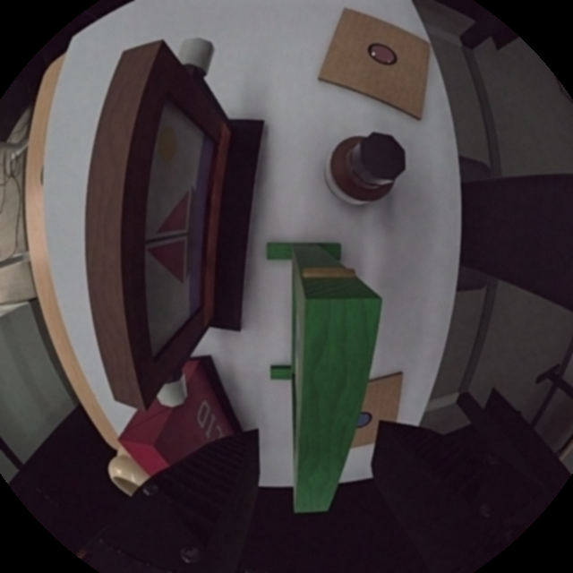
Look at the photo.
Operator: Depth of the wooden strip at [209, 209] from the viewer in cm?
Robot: Approx. 15.4 cm.
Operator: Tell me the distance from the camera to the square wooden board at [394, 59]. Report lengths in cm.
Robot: Approx. 13.8 cm.
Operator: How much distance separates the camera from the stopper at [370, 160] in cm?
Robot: Approx. 11.7 cm.
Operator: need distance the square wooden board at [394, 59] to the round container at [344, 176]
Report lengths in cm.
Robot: Approx. 16.4 cm.
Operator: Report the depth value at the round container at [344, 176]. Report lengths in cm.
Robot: Approx. 14.9 cm.
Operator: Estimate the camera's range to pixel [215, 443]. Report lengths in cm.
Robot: Approx. 6.2 cm.
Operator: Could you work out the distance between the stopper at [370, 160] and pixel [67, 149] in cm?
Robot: Approx. 33.1 cm.
